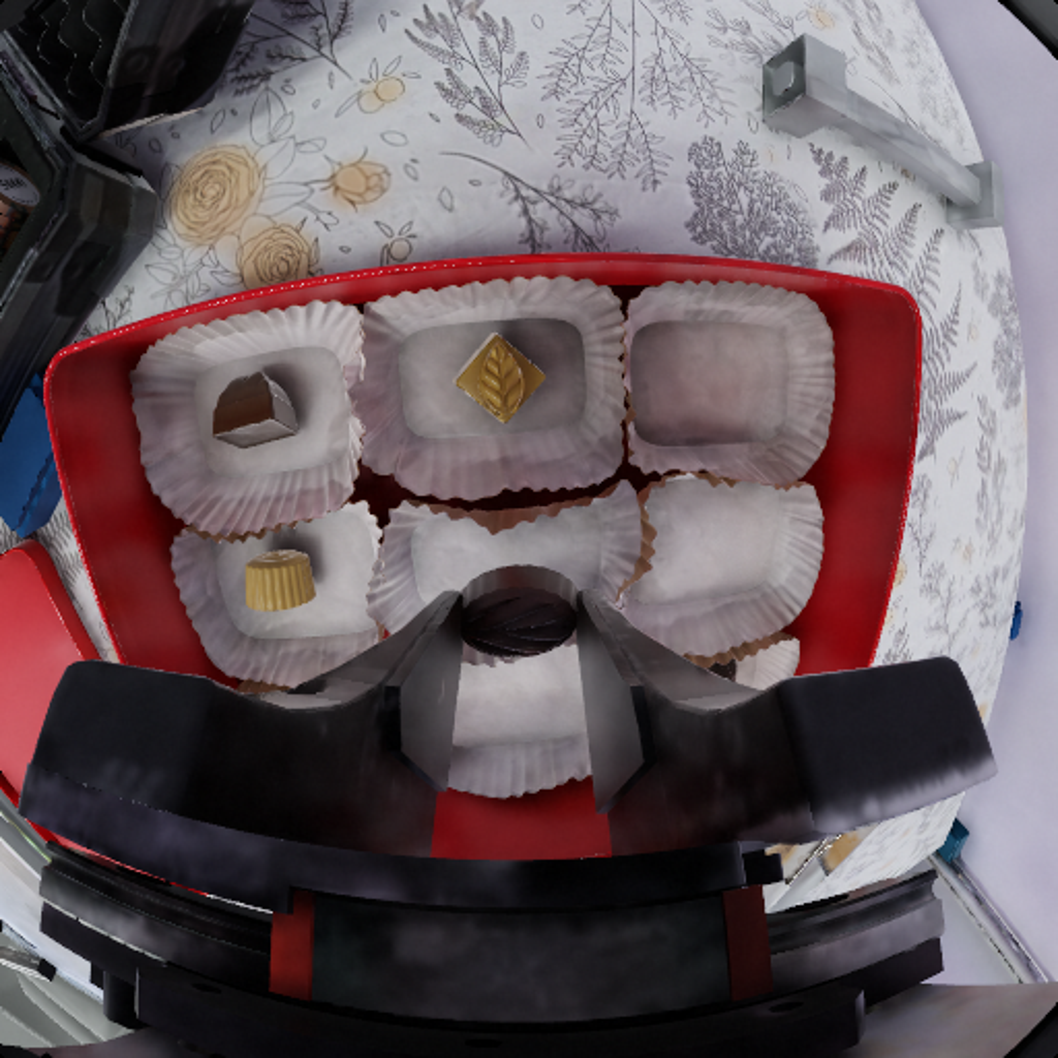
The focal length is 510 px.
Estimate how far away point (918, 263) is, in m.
0.167
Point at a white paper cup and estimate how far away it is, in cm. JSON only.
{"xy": [730, 412], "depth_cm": 17.8}
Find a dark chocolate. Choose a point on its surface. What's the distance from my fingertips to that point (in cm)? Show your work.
Where the fingertips would meet: at (517, 583), depth ≈ 14.2 cm
Dark chocolate: at (492, 623), depth ≈ 13.6 cm
Forward = object depth − fingertip depth = 13.6 − 14.2 = -0.6 cm
Right of the fingertips ≈ -0.6 cm
Down from the fingertips ≈ 1.0 cm
Total distance = √(forward² + right² + down²) = √((-0.6)² + (-0.6)² + 1.0²) = 1.3 cm
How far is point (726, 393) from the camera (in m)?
0.176
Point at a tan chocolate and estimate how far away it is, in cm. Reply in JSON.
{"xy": [279, 577], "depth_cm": 15.6}
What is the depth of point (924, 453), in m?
0.199
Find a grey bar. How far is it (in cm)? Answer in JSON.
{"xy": [800, 69], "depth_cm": 11.5}
